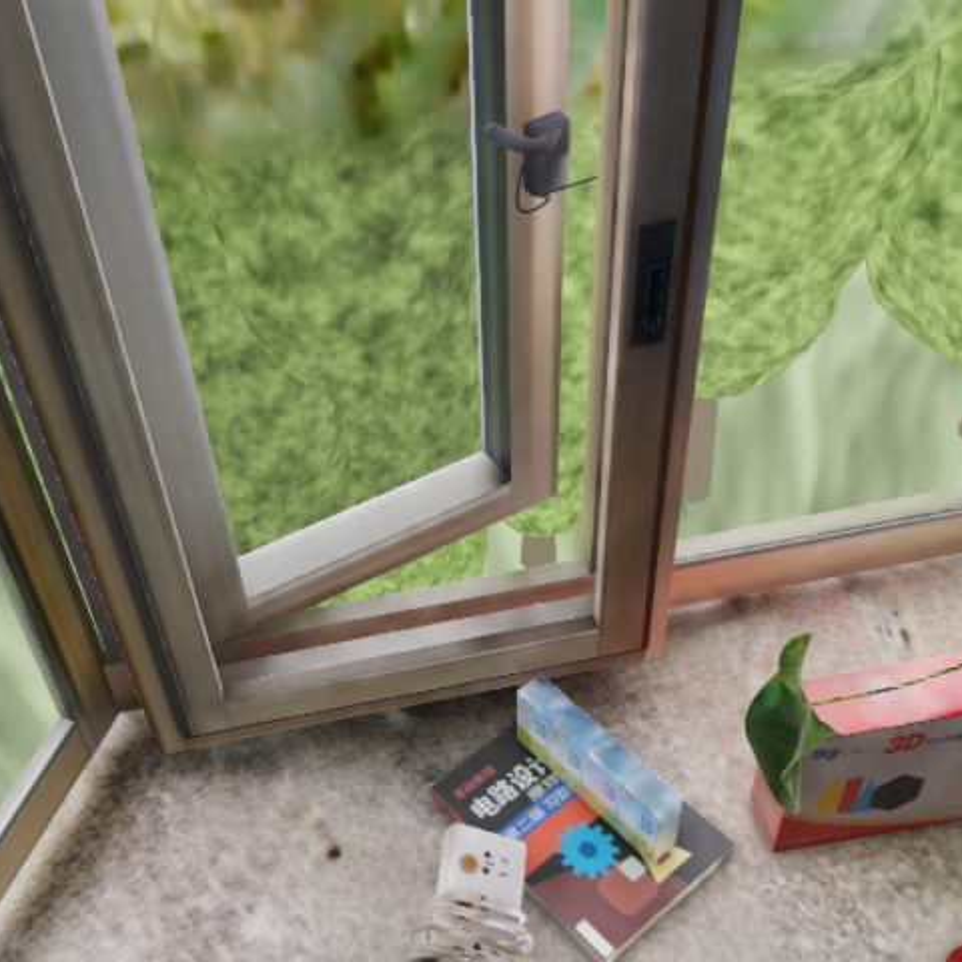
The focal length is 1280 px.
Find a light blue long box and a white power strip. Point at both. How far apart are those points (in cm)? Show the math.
Light blue long box: pixel (614, 798), depth ≈ 131.4 cm
White power strip: pixel (473, 906), depth ≈ 123.7 cm
Offset in the image plane ≈ 17.5 cm
Depth offset = 131.4 − 123.7 = 7.7 cm
Straight-line distance = √(offset in the image plane² + depth offset²) = √(17.5² + 7.7²) = 19.1 cm
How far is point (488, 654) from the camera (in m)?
1.408
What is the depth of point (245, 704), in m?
1.401
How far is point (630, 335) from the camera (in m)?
1.118
